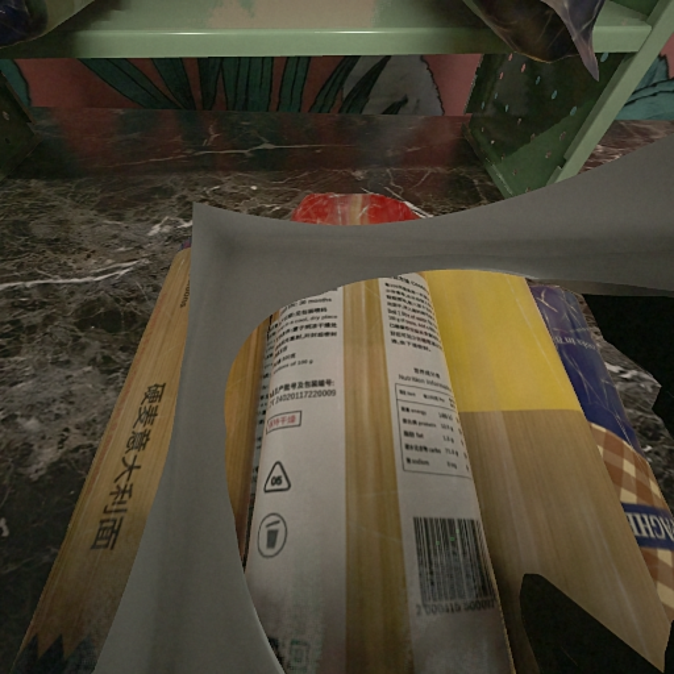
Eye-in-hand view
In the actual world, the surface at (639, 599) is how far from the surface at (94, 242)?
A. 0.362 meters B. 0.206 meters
A
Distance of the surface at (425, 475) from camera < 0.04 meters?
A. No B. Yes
A
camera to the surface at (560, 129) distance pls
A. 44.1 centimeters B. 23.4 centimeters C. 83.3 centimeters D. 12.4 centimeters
B
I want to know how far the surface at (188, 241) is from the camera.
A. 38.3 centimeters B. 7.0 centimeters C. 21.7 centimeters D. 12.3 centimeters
C
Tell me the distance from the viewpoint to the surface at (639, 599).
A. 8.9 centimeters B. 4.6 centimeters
A
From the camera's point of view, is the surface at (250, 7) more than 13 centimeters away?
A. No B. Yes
B
